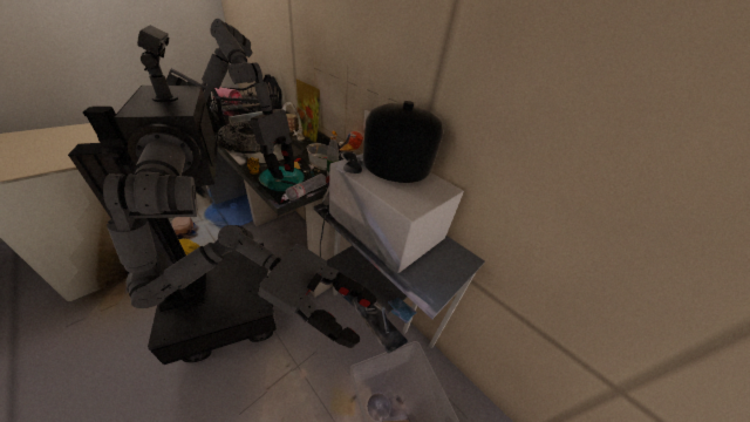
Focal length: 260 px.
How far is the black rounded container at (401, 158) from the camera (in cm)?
97.6
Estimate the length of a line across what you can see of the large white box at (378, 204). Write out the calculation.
Actual size ≈ 57.6 cm
Edge pixels: (329, 180), (444, 237)
Size in the image = √((444 − 329)² + (237 − 180)²) = 128 px
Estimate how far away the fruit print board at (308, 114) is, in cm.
163.1
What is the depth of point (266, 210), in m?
2.338
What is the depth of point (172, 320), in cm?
122.8
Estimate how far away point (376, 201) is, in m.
0.956
